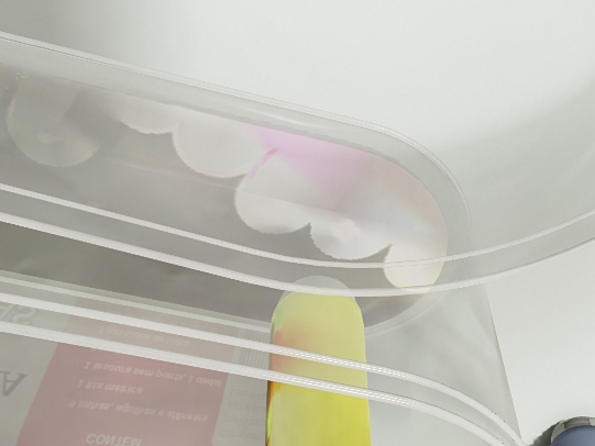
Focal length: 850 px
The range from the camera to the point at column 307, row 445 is 11.8 cm.
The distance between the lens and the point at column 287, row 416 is 12.3 cm.
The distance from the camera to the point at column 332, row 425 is 12.1 cm.
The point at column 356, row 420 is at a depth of 12.4 cm.
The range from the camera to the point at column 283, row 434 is 12.1 cm.
